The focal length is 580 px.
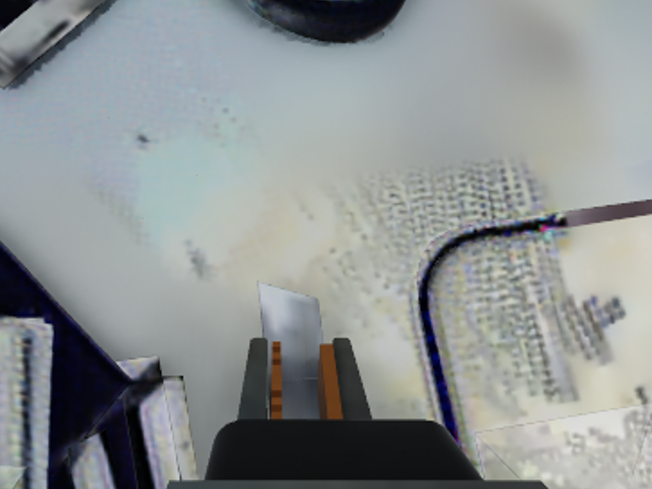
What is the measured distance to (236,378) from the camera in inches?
5.82

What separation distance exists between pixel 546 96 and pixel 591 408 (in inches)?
3.63

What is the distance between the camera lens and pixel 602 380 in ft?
0.528

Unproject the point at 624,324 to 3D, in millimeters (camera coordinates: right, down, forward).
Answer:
(81, 23, 166)

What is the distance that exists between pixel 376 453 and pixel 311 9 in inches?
5.86

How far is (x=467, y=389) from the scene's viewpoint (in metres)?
0.155

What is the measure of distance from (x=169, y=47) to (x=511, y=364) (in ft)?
0.435

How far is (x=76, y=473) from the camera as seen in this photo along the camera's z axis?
0.424ft

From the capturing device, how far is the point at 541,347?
16.1 centimetres

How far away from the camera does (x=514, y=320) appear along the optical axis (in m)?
0.162

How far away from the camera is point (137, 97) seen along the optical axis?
16.7cm

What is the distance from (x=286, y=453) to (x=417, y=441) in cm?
1.2

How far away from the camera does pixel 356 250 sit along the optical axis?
0.163m

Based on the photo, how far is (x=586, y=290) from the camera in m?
0.168

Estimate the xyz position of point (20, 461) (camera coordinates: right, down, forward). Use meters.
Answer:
(-0.071, 0.050, 0.126)

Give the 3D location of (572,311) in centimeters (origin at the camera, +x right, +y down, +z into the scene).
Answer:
(6.7, 1.9, 16.5)

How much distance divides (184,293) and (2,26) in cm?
9.5

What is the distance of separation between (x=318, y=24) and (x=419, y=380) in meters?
0.105
